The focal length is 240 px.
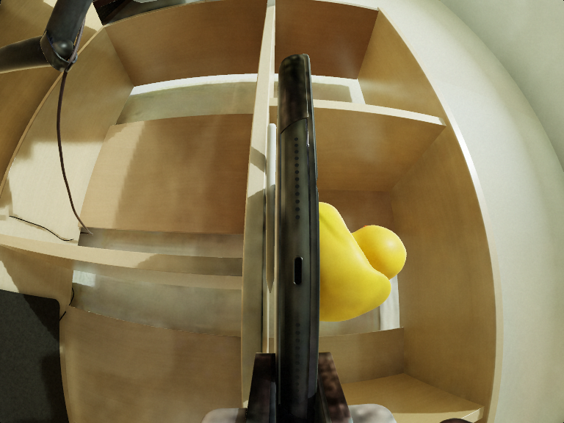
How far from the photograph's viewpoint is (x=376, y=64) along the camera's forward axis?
50.4cm

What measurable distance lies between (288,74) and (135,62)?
29.85 inches

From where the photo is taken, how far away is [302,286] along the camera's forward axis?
6.2 centimetres

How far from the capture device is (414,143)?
0.33m

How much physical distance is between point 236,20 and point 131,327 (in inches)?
28.97

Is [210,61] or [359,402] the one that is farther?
[210,61]

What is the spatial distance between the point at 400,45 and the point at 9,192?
803mm

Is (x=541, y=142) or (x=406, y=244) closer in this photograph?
(x=406, y=244)

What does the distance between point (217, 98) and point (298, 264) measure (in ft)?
2.35

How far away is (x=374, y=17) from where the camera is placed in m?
0.45

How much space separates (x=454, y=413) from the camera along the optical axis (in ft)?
0.52

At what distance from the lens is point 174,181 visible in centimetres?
48.7

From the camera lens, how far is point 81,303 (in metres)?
0.43

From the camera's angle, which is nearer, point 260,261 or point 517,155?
point 260,261

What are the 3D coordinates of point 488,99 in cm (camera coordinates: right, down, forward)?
(98.5, -53.4, 76.8)

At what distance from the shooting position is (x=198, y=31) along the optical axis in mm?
490

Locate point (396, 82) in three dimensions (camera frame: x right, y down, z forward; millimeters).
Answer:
(240, -270, 420)
